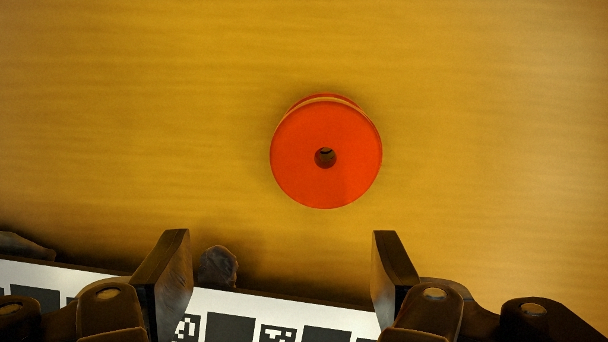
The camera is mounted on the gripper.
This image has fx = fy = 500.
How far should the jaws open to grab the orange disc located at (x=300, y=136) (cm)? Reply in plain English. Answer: Side to side, the width of the orange disc located at (x=300, y=136) is about 3.8 cm.
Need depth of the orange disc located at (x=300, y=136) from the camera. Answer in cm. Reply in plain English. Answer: The range from the camera to the orange disc located at (x=300, y=136) is 16.6 cm.
